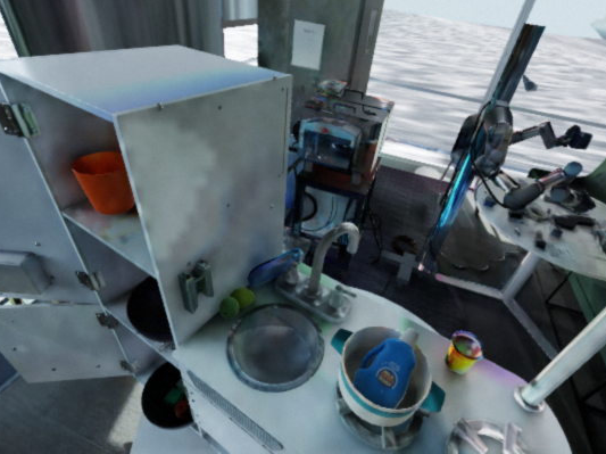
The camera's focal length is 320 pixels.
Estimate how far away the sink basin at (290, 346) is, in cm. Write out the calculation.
True size ≈ 16.4 cm
Edge pixels: (241, 381), (308, 314)
Apparent size = √((308 − 241)² + (381 − 314)²) = 95 px
Distance = focal length × true size / apparent size = 320 × 16.4 / 95 = 55.2 cm
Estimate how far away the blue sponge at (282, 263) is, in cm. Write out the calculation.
True size ≈ 12.1 cm
Edge pixels: (248, 280), (304, 253)
Apparent size = √((304 − 248)² + (280 − 253)²) = 62 px
Distance = focal length × true size / apparent size = 320 × 12.1 / 62 = 62.5 cm
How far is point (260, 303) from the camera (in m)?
0.61
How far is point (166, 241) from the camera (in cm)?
40.8
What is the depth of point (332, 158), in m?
1.74
